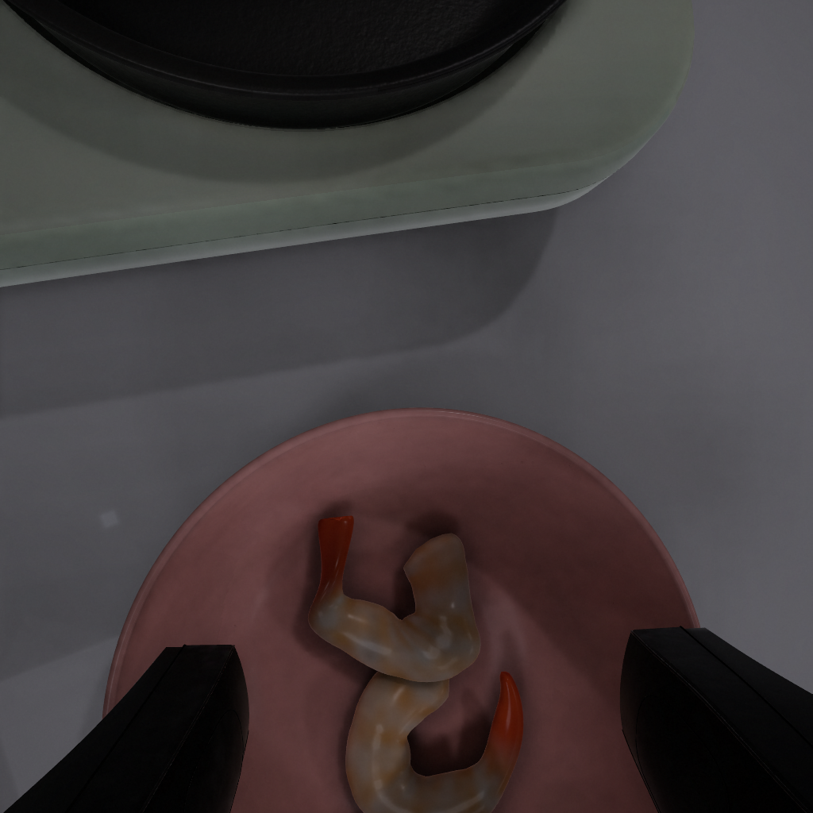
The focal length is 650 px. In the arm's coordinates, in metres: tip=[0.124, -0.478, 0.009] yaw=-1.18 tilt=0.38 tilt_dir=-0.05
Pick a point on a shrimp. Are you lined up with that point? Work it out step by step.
Shrimp: pixel (358, 630)
Where the gripper would land: (387, 613)
Error right in the picture ≈ -0.008 m
Error up in the picture ≈ -0.003 m
Picture right, in the arm's axes = (cos(yaw), sin(yaw)) = (cos(-1.18), sin(-1.18)) = (0.381, -0.925)
Picture up, in the arm's axes = (-sin(yaw), cos(yaw)) = (0.925, 0.381)
Move = error right × picture right + error up × picture up = -0.008 × (0.381, -0.925) + (-0.003) × (0.925, 0.381) = (-0.006, 0.006) m
Goal = tip + move = (0.124, -0.478) + (-0.006, 0.006) = (0.118, -0.472) m
Distance to move = √((-0.006)² + 0.006²) = 0.008 m
Lined up (within 0.02 m)? 0.008 < 0.02, so yes
